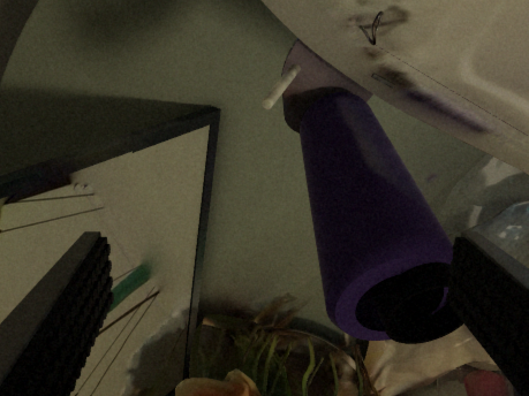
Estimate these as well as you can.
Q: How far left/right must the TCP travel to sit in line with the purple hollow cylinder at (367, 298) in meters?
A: 0.045 right
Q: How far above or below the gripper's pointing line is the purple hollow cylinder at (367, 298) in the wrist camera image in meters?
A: 0.049 down
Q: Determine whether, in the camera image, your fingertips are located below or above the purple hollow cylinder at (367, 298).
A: above
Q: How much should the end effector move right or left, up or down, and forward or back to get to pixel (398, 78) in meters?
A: 0.065 right, 0.042 up, 0.100 forward
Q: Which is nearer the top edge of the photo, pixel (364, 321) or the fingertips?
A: the fingertips
